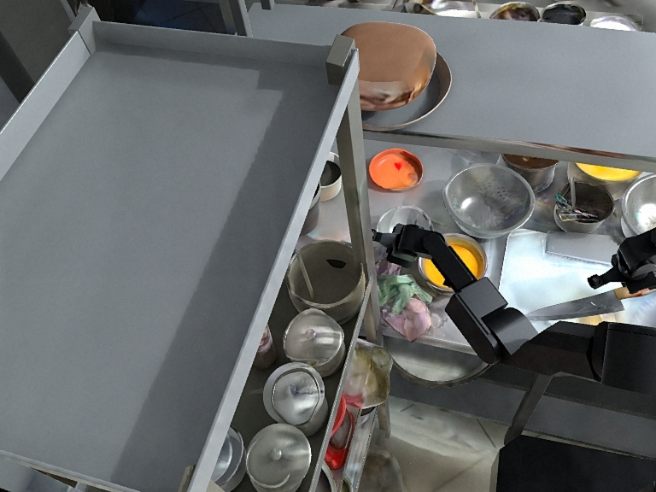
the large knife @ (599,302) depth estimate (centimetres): 151
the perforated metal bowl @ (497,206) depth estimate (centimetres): 174
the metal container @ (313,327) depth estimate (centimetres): 116
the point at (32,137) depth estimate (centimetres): 82
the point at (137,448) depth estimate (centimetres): 58
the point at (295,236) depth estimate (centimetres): 68
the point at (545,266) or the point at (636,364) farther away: point at (545,266)
